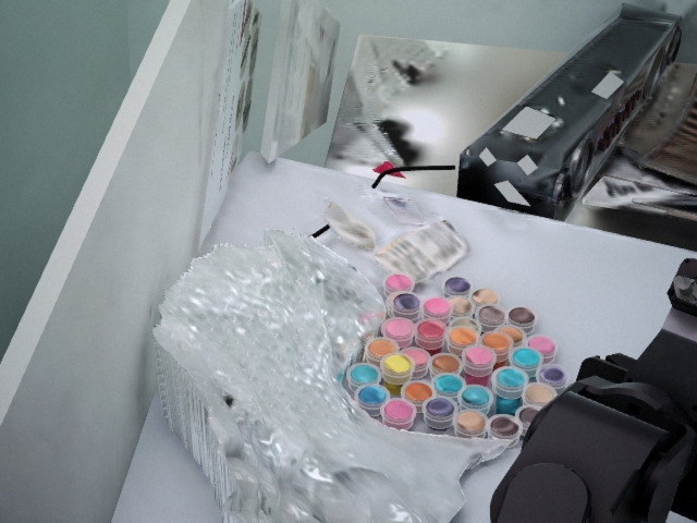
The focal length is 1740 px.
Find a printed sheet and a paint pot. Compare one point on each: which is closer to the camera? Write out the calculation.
Printed sheet: pixel (218, 173), depth: about 138.7 cm
Paint pot: pixel (509, 429), depth: about 119.6 cm
Compare the depths: 119.6 < 138.7
Closer to the camera: paint pot
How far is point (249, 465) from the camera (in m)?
1.116
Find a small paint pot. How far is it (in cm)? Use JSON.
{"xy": [471, 336], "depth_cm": 126.2}
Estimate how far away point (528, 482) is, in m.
0.853
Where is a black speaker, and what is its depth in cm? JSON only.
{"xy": [572, 114], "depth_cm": 149.5}
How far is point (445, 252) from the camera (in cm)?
137.7
